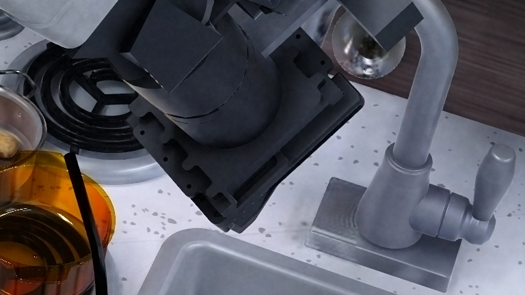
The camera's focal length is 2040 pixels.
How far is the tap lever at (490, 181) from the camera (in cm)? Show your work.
Physical span ≈ 2.1 cm
Opposite edges: (476, 174), (508, 190)
Apparent span = √((508 − 476)² + (190 − 174)²) = 36 px
Depth = focal length × physical span / apparent span = 2040 × 2.1 / 36 = 119.0 cm
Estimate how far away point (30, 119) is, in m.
1.258
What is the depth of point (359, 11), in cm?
99.4
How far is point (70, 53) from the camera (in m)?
0.857
